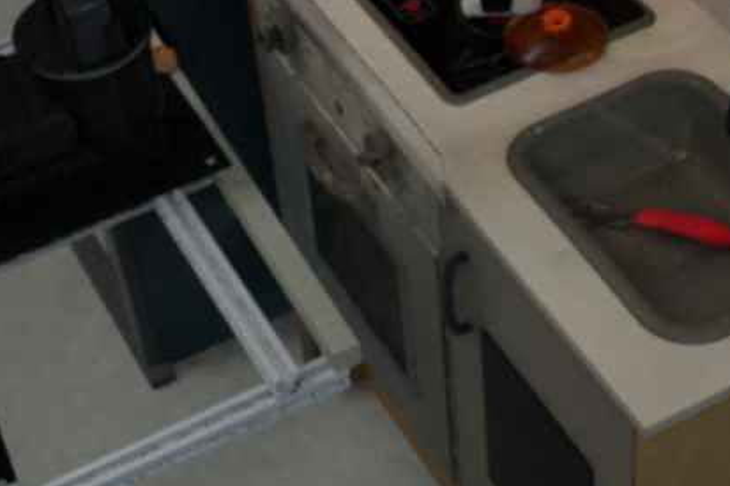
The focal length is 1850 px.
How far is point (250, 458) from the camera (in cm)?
199.5
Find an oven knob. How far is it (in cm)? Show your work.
Location: (389, 167)
Edge pixels: (366, 134), (388, 180)
Apparent span = √((388 − 366)² + (180 − 134)²) = 51 px
Actual span ≈ 4.2 cm
Distance = focal length × actual span / apparent span = 1850 × 4.2 / 51 = 152.4 cm
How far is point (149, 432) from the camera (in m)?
2.030
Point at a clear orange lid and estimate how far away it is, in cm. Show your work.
Location: (557, 41)
Edge pixels: (504, 37), (609, 37)
Apparent span = 609 − 504 = 105 px
Actual span ≈ 8.4 cm
Distance = focal length × actual span / apparent span = 1850 × 8.4 / 105 = 148.0 cm
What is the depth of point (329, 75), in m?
1.561
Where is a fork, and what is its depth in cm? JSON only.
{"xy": [693, 223], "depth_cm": 139.4}
